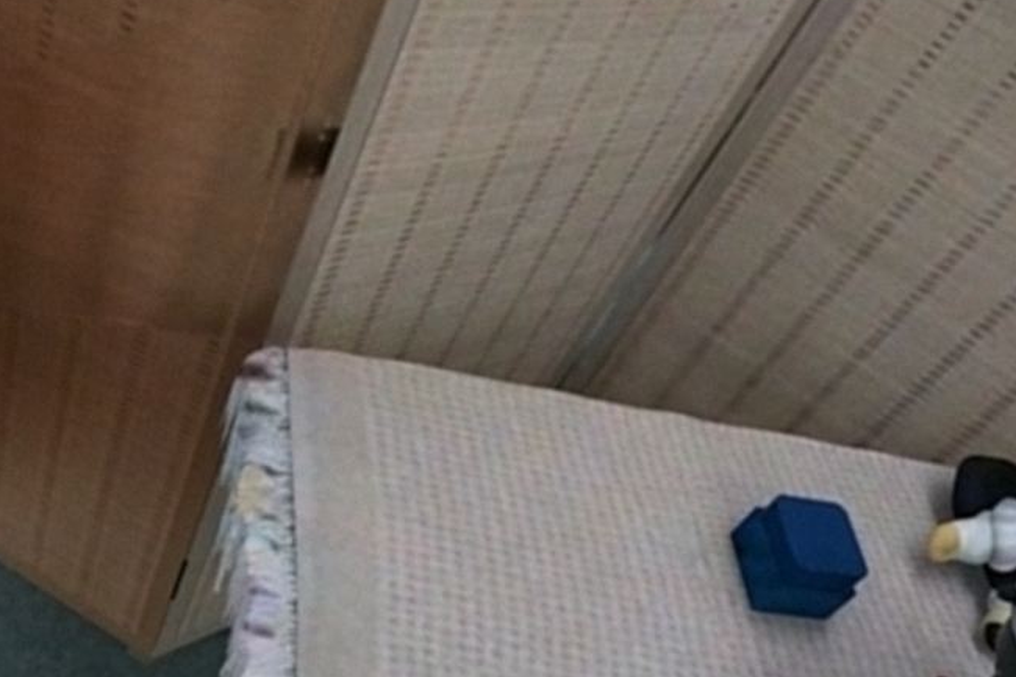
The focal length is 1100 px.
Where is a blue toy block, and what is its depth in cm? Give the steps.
Location: (796, 568)
Endpoints: (782, 494), (817, 619)
Apparent size = √((817 - 782)² + (619 - 494)²) = 130 px
Actual size ≈ 9.3 cm
Depth = focal length × actual size / apparent size = 1100 × 9.3 / 130 = 78.7 cm
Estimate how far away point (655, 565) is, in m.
0.77
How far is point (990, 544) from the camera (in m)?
0.83
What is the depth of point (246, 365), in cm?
78.4
